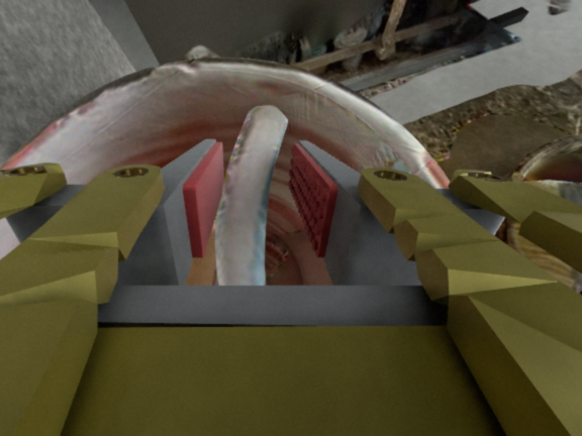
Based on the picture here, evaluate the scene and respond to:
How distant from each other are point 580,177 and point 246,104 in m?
0.355

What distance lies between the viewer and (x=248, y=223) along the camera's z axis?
93 mm

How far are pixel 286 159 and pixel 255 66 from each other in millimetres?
62

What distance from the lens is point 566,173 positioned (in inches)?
11.44

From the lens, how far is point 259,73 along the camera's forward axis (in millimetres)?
130

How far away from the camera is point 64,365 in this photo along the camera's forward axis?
0.012 m

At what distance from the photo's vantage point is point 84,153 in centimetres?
14.5

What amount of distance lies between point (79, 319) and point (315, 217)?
58 millimetres

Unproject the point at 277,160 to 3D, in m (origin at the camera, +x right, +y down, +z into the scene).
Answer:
(-0.014, -0.044, 0.174)

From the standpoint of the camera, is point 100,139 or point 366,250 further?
point 100,139

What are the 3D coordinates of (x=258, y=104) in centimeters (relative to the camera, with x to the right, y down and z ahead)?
(-2.4, -7.3, 14.4)

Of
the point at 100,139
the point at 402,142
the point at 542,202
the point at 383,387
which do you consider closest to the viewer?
the point at 383,387

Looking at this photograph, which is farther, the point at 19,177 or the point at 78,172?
the point at 78,172

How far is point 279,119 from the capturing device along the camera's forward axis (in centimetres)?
11.7

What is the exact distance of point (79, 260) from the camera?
0.059 feet

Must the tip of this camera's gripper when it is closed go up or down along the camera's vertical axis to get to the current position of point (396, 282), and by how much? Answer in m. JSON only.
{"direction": "down", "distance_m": 0.038}

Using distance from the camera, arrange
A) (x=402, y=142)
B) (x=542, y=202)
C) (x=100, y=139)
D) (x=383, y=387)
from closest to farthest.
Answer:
(x=383, y=387) < (x=542, y=202) < (x=402, y=142) < (x=100, y=139)

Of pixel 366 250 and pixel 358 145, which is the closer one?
pixel 366 250

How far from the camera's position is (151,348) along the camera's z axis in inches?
0.67

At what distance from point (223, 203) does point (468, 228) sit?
8.3cm

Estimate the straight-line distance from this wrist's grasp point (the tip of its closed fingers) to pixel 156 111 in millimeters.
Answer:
105

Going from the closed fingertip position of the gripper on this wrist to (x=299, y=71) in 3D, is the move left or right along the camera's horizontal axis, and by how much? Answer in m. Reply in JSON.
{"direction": "right", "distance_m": 0.020}

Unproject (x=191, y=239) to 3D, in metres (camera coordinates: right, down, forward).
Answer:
(-0.027, 0.005, 0.057)

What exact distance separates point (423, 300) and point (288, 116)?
138 millimetres

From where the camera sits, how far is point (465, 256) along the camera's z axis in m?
0.026

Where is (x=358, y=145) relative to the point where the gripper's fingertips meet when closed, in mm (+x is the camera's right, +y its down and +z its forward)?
(49, -14, 20)
